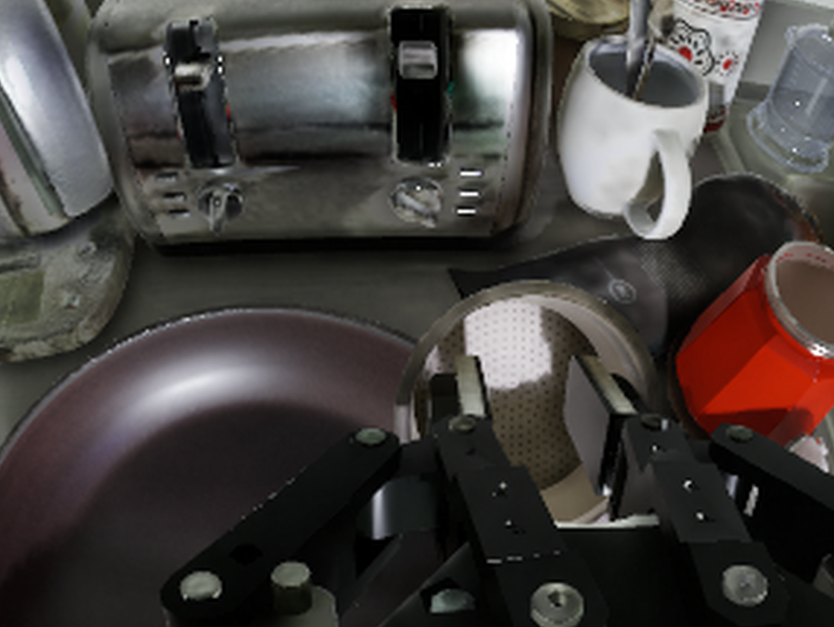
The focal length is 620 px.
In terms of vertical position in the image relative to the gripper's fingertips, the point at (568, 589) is further down.
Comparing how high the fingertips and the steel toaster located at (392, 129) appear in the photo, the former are lower.
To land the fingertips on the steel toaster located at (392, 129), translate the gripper 1.6 inches left, 2.4 inches up and 7.6 inches forward.
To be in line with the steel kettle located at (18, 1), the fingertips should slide 8.8 inches left.
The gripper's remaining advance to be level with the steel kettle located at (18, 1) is 4.8 inches.
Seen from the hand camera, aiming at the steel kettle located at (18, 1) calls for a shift up.
